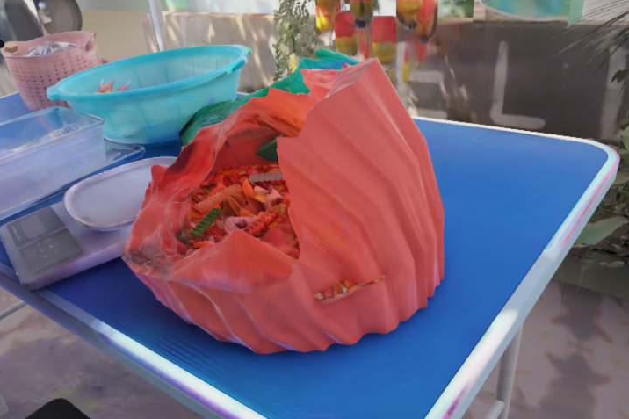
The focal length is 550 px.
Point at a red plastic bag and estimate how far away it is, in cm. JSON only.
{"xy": [368, 233], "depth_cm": 40.1}
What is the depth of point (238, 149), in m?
0.648
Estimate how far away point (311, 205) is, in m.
0.384
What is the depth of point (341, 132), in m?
0.386
